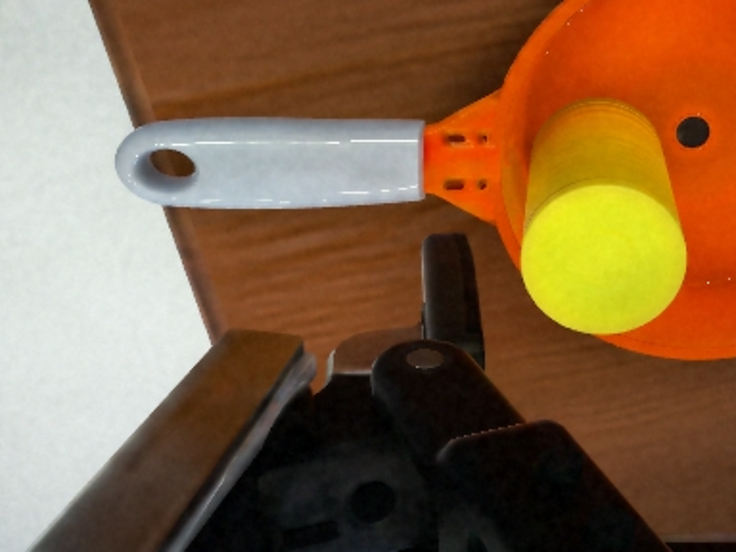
The yellow cylinder located at 591,244 is at a depth of twenty centimetres.
The yellow cylinder located at 591,244 lies at a distance from the surface at 418,485 of about nine centimetres.
The surface at 413,292 appears at a camera distance of twenty-seven centimetres.
Measured from the camera, the farther of the surface at 418,485 and the surface at 286,248 is the surface at 286,248.
From the viewpoint of this photo, the surface at 359,144 is twenty-two centimetres away.
